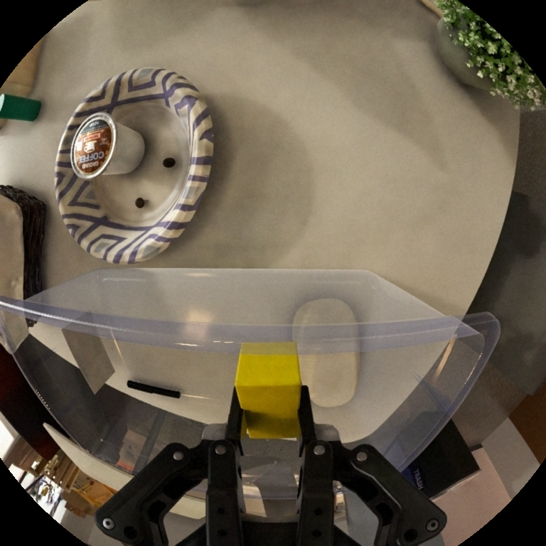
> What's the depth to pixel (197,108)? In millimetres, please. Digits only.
108
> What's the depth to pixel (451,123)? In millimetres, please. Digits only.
131
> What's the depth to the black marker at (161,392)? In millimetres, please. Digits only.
224
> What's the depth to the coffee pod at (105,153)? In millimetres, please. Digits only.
104
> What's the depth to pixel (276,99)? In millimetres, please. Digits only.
136
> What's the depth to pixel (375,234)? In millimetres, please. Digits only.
170
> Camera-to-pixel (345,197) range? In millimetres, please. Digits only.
161
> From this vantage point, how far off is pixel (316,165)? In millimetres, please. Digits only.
153
